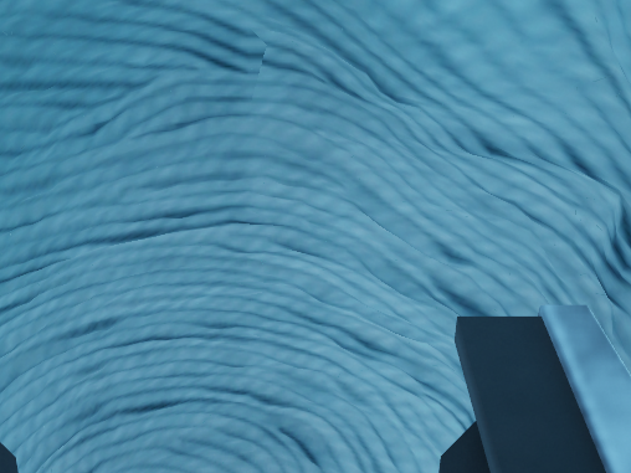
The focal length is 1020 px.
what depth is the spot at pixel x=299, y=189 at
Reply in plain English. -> 170 mm or so.
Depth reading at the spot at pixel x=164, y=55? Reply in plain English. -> I'd estimate 146 mm.
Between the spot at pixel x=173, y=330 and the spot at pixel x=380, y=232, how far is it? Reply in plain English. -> Just about 49 mm.
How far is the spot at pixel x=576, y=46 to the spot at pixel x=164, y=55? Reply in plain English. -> approx 58 mm
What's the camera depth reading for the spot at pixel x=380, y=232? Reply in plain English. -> It's roughly 171 mm from the lens.
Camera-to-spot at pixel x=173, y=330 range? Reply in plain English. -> Depth: 195 mm.
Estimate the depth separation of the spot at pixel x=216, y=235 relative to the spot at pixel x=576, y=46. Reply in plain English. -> Close to 57 mm.
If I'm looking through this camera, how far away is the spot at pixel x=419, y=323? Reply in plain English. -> The depth is 182 mm.
